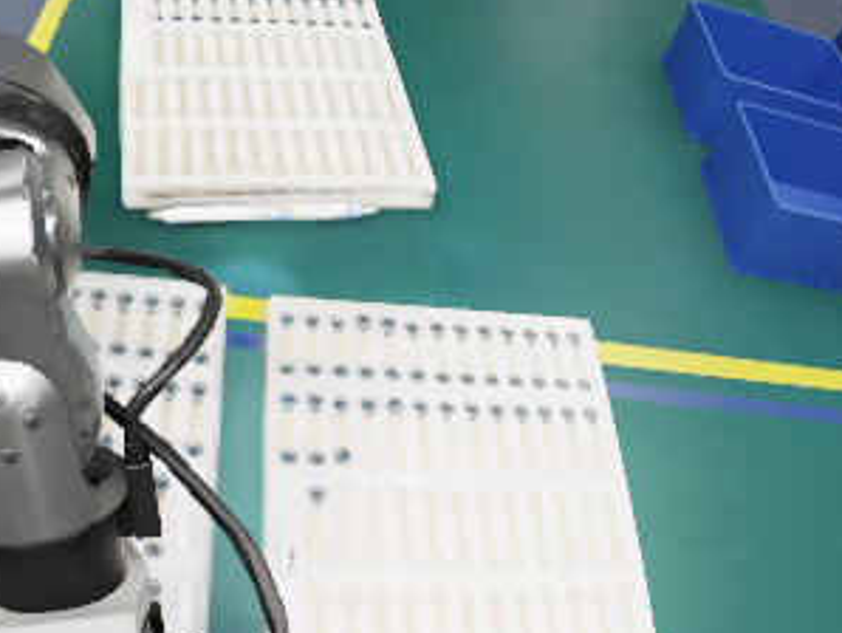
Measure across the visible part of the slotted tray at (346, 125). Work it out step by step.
Actual size ~ 21.1 cm
Edges: (124, 85), (403, 88)
Apparent size = sqrt((403 - 124)**2 + (88 - 85)**2) = 279 px
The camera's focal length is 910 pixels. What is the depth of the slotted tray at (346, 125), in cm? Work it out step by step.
Distance = focal length * actual size / apparent size = 910 * 21.1 / 279 = 68.8 cm
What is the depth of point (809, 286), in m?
0.649
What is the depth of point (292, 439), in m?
0.501
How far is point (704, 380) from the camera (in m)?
0.574
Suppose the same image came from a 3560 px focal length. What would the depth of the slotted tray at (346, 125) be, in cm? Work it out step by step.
Distance = focal length * actual size / apparent size = 3560 * 21.1 / 279 = 269.2 cm
